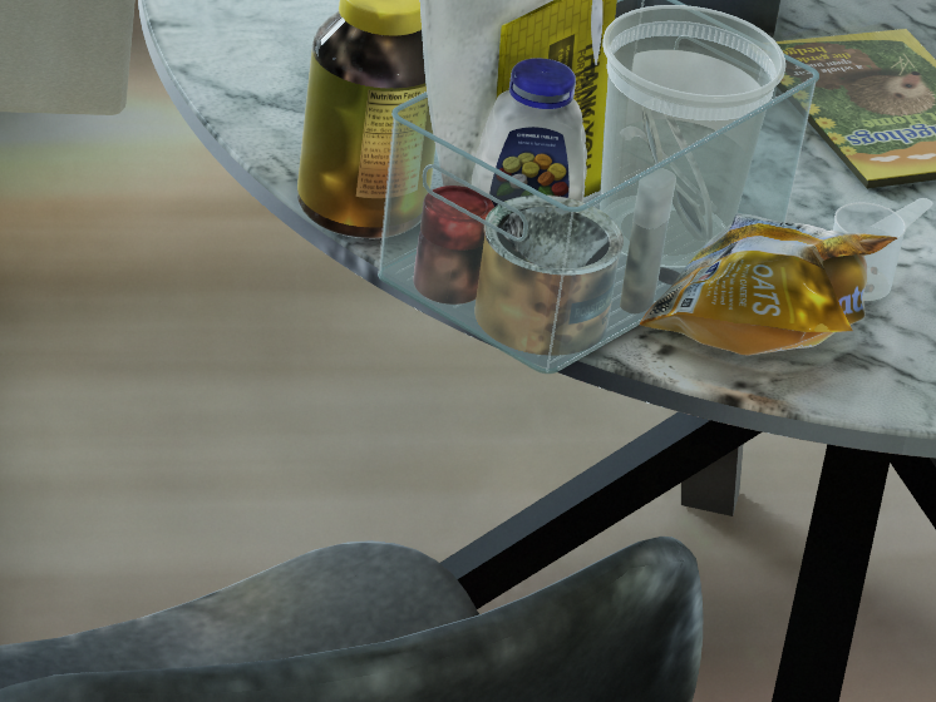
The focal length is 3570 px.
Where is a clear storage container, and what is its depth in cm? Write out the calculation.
Pixel: (444, 250)
Endpoints: (381, 244), (790, 201)
Apparent size = √((790 - 381)² + (244 - 201)²) = 411 px
Actual size ≈ 27.4 cm
Depth = focal length × actual size / apparent size = 3570 × 27.4 / 411 = 238.0 cm
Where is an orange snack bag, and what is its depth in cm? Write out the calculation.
Pixel: (760, 300)
Endpoints: (757, 354), (777, 222)
Apparent size = √((777 - 757)² + (354 - 222)²) = 134 px
Actual size ≈ 8.4 cm
Depth = focal length × actual size / apparent size = 3570 × 8.4 / 134 = 223.8 cm
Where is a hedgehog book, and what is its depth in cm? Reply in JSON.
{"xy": [904, 138], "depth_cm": 246.4}
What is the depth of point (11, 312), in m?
3.427
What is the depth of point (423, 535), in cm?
323.7
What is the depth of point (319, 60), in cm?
221.1
